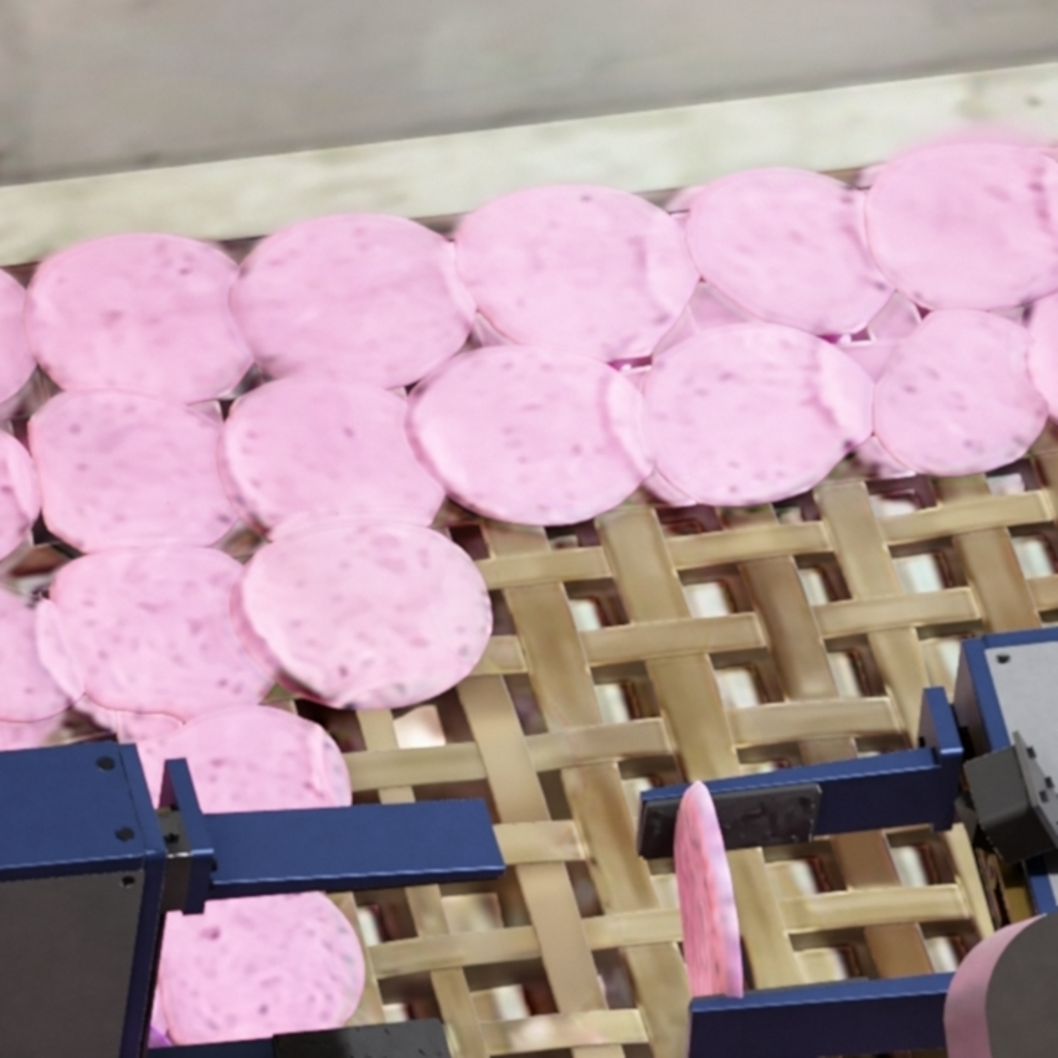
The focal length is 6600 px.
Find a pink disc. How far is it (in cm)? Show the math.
Location: (165, 654)
Opposite edges: (76, 656), (229, 614)
Size in the image = √((229 − 76)² + (656 − 614)²) = 159 px
Physical size ≈ 5.4 cm
Distance = focal length × physical size / size in the image = 6600 × 5.4 / 159 = 224.2 cm
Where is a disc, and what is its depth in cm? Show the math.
Location: (556, 243)
Opposite edges: (454, 243), (693, 294)
Size in the image = √((693 − 454)² + (294 − 243)²) = 244 px
Physical size ≈ 8.5 cm
Distance = focal length × physical size / size in the image = 6600 × 8.5 / 244 = 229.9 cm
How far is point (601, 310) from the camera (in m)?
2.273
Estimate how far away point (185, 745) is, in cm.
214.5
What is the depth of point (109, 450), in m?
2.228
